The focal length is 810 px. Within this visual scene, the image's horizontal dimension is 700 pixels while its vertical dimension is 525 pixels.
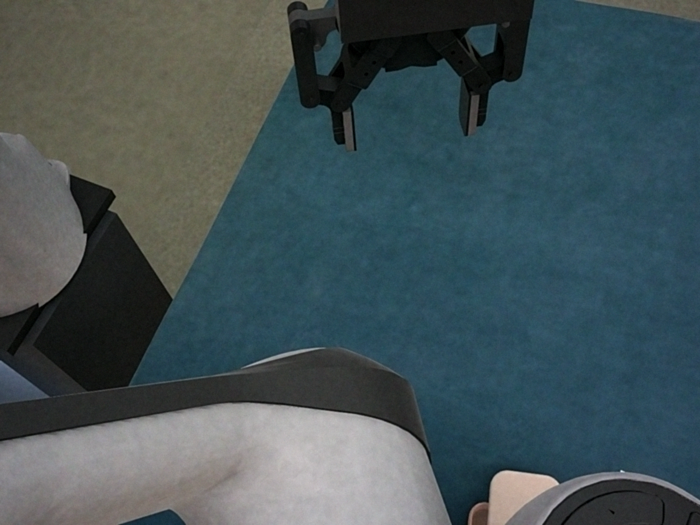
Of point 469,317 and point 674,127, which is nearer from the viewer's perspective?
point 469,317

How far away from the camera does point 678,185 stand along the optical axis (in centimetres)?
71.5

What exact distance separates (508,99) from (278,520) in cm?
57.9

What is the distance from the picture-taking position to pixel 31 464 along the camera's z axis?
20.6cm

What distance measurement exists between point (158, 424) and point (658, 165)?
602mm

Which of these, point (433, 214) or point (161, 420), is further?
point (433, 214)

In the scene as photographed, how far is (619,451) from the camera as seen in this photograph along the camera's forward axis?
0.616m

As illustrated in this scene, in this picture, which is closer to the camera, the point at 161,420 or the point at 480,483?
the point at 161,420

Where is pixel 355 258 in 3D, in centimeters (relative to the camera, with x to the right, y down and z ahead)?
(0.5, -0.3, 70.5)

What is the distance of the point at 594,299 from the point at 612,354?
0.049 m

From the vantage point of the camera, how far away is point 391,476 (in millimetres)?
288

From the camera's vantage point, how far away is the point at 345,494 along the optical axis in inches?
10.91

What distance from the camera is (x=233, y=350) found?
67.5 cm

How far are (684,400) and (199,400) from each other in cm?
48.6

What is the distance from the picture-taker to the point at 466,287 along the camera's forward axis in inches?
26.99

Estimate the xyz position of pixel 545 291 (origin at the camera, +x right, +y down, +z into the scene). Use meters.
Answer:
(0.164, 0.025, 0.679)

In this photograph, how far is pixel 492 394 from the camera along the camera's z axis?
642mm

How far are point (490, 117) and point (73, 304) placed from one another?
42.2cm

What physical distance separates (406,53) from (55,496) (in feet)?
1.097

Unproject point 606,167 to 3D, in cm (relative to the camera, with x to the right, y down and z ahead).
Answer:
(23.2, -8.6, 72.9)

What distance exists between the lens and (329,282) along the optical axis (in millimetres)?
697

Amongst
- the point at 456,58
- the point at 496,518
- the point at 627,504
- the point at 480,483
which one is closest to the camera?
the point at 627,504

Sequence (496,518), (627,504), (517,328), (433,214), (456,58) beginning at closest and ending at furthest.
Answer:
(627,504)
(456,58)
(496,518)
(517,328)
(433,214)
